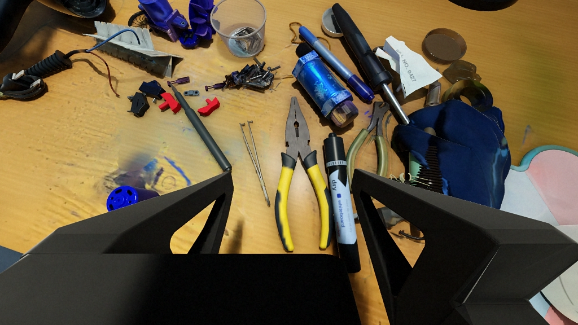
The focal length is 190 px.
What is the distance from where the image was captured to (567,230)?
167mm

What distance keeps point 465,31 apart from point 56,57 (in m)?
0.526

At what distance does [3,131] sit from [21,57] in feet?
0.348

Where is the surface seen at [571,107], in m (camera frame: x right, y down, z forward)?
(0.334, -0.065, 0.227)

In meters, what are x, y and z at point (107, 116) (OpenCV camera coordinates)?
(-0.216, -0.055, 0.228)

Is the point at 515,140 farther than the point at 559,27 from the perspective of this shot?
No

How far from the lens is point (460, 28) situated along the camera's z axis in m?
0.259

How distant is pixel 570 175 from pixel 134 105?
1.573 ft

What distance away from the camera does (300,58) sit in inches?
8.12

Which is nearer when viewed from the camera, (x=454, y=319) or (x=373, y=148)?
(x=454, y=319)

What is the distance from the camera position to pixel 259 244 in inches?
7.47

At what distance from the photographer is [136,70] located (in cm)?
24.5

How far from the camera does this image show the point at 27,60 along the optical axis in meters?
0.251

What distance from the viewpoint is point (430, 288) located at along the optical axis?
0.188 ft

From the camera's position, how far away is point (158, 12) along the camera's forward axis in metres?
0.226

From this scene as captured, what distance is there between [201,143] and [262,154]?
71 millimetres

